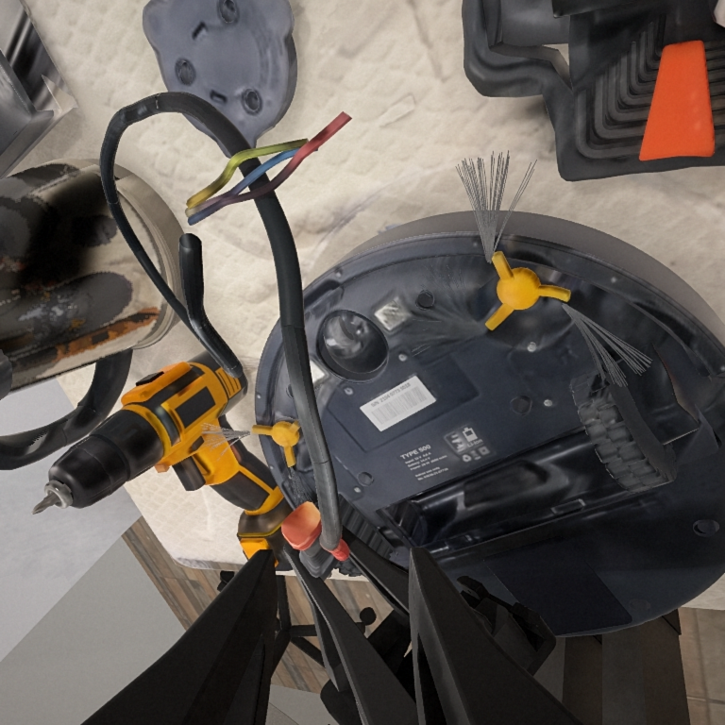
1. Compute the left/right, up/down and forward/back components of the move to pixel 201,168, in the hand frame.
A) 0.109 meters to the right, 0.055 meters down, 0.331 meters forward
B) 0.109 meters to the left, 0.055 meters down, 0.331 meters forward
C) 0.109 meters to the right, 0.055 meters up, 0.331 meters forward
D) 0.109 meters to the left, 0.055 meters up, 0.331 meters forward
D
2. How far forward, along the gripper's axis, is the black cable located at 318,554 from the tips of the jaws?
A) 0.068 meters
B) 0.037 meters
A
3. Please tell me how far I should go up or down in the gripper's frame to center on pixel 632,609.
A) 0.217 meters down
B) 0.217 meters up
A
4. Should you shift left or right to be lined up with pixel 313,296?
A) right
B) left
B
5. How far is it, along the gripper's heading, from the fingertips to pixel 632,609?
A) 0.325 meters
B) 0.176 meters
B
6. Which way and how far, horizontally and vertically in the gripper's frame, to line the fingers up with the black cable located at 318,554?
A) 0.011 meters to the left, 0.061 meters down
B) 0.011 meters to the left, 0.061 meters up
A
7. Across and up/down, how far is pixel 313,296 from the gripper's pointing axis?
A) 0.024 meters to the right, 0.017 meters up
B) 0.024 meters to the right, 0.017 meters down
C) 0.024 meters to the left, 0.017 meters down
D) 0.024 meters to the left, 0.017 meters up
C
